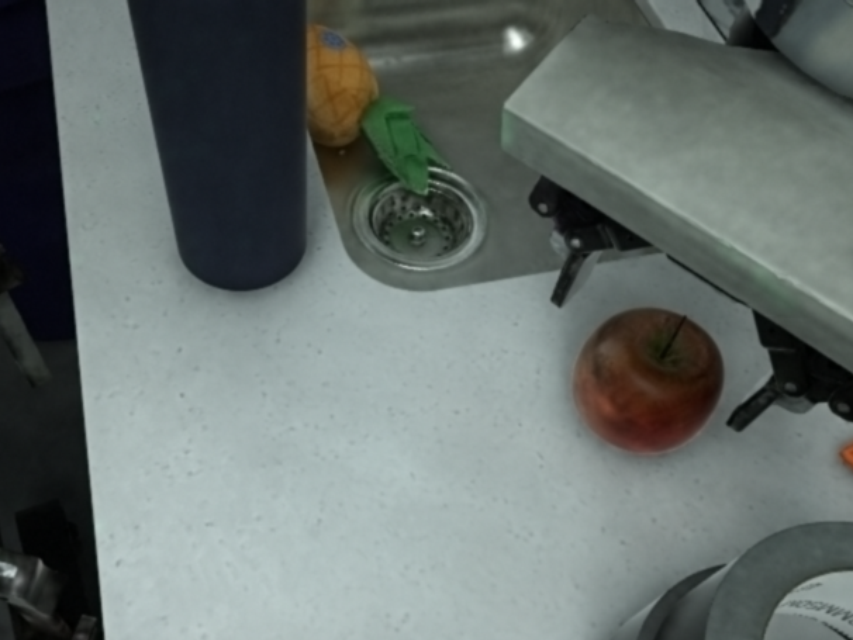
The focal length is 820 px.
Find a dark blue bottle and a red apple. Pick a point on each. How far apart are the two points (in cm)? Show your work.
Dark blue bottle: at (225, 222), depth ≈ 39.3 cm
Red apple: at (660, 391), depth ≈ 35.5 cm
Gap in the image plane ≈ 21.0 cm
Depth gap = 39.3 − 35.5 = 3.8 cm
Total distance = √(gap in the image plane² + depth gap²) = √(21.0² + 3.8²) = 21.3 cm
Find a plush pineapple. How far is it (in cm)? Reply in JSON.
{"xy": [334, 117], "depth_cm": 66.6}
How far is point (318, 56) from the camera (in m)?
0.653
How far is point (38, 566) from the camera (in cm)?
35.5
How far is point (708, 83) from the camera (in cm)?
19.5
